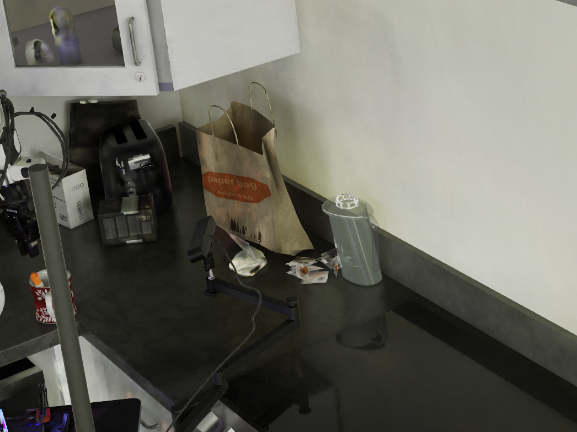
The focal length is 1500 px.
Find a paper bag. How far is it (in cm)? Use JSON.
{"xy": [227, 147], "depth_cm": 341.3}
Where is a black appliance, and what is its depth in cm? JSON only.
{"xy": [147, 166], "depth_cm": 371.6}
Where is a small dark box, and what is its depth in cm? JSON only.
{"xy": [129, 219], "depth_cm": 362.9}
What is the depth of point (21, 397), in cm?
349.1
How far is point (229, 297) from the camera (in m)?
3.371
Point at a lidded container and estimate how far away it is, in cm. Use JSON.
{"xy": [330, 208], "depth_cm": 333.3}
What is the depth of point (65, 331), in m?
2.355
